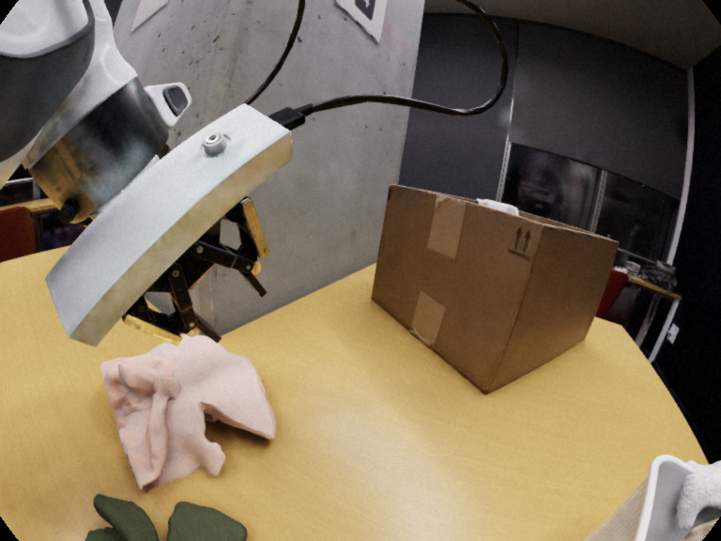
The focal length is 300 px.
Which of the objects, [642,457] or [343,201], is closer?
[642,457]

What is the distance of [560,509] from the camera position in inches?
8.02

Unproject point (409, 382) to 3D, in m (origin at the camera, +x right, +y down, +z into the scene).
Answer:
(0.074, 0.168, 0.424)

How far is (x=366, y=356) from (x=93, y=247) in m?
0.431

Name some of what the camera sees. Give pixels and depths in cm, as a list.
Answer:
- brown cardboard box [443, 265]: 48.7 cm

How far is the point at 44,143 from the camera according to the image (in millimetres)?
75

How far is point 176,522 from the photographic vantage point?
13.9 cm

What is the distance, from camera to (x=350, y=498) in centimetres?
23.1

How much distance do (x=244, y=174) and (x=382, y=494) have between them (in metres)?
0.297

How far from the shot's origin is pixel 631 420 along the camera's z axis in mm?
328

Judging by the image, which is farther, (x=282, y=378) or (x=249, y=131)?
(x=282, y=378)

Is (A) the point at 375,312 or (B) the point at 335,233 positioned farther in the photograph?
(B) the point at 335,233

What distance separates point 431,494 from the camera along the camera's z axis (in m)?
0.241

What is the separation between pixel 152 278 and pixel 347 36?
64.4 cm

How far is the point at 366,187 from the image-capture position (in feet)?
2.589

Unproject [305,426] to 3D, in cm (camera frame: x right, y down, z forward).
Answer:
(-6.4, 18.2, 31.4)

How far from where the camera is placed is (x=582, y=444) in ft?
0.970

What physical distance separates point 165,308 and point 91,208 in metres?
0.452
